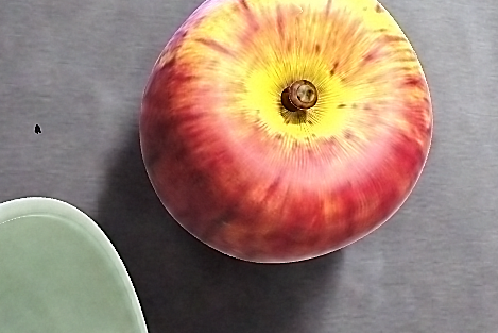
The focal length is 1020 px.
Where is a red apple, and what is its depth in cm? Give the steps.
Location: (254, 83)
Edges: (146, 169), (421, 66)
Span in the image = √((421 - 146)² + (169 - 66)²) = 294 px
True span ≈ 6.9 cm
Distance = focal length · true span / span in the image = 1020 · 6.9 / 294 = 23.9 cm
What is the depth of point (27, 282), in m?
0.19
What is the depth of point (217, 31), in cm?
23.0
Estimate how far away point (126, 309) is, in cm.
21.3
